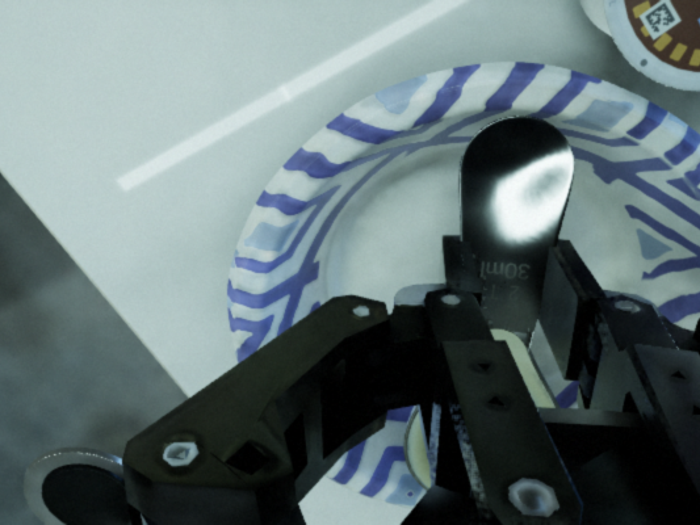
- which one closer to camera, point (516, 83) or point (277, 303)?
- Point (516, 83).
- Depth of point (213, 343) from the viewer (metres)?
- Roughly 0.23 m.
- Depth estimate for point (524, 272), please. Report lengths in metres.
- Roughly 0.16 m.
- When you look at this picture and think about how far things are from the camera, which would you say is nearer, point (339, 20) or point (124, 517)?
- Point (339, 20).
- How far is point (516, 83) located from point (124, 517) (metres)?
- Roughly 0.52 m.
